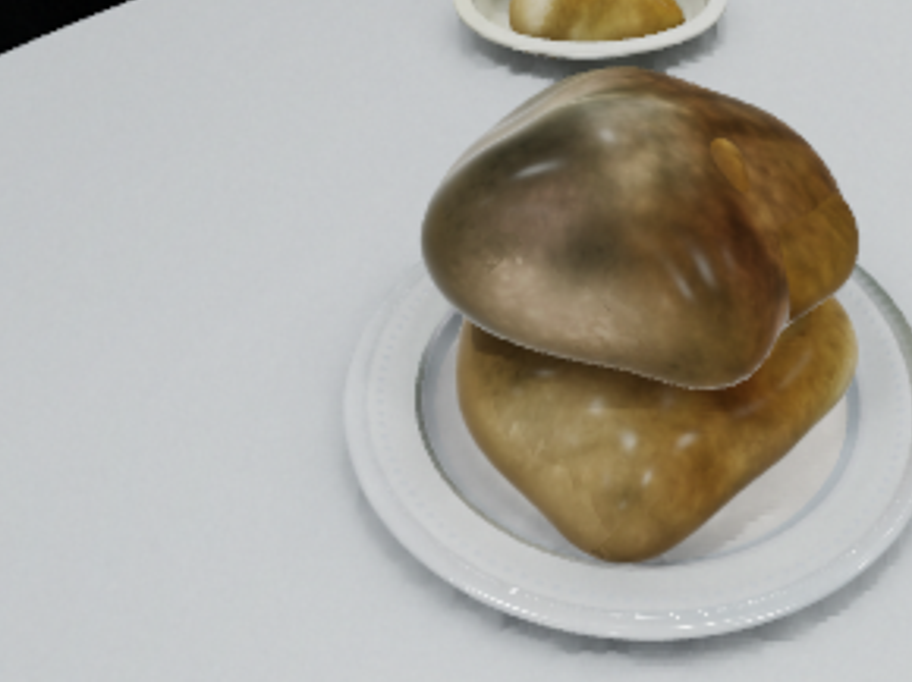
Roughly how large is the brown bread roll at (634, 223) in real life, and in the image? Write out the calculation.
True size: about 10.8 cm
Endpoints: (454, 163), (839, 291)
Apparent size = sqrt((839 - 454)^2 + (291 - 163)^2) = 406 px
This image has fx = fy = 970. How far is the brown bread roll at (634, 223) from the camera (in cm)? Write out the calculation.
Depth = focal length * true size / apparent size = 970 * 10.8 / 406 = 25.8 cm
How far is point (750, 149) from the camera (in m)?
0.253
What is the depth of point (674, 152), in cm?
24.1
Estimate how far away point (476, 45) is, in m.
0.487
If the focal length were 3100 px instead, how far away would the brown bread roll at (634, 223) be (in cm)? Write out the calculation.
Depth = focal length * true size / apparent size = 3100 * 10.8 / 406 = 82.5 cm
